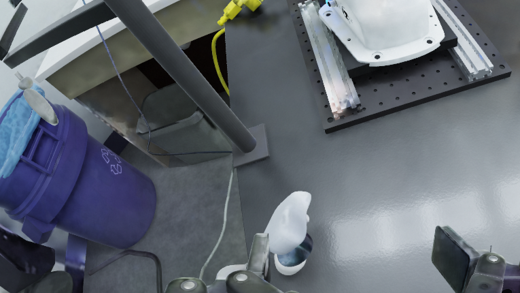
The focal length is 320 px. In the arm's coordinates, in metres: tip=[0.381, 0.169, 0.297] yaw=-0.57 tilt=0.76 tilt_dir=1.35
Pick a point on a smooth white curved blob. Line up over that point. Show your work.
Smooth white curved blob: pixel (287, 236)
Spot straight below the gripper: (377, 275)
Offset right in the picture ≈ -0.063 m
Offset up in the picture ≈ 0.025 m
Picture right, in the arm's axes = (cos(yaw), sin(yaw)) = (cos(-0.57), sin(-0.57)) = (0.842, -0.540)
Picture up, in the arm's axes = (-sin(yaw), cos(yaw)) = (0.540, 0.842)
Move = offset right × picture right + offset up × picture up = -0.063 × (0.842, -0.540) + 0.025 × (0.540, 0.842) = (-0.040, 0.055) m
New position = tip + move = (0.381, 0.169) + (-0.040, 0.055) = (0.341, 0.224) m
Length of the move = √((-0.040)² + 0.055²) = 0.068 m
Lined up before moving (within 0.02 m)? 0.068 ≥ 0.02, so no
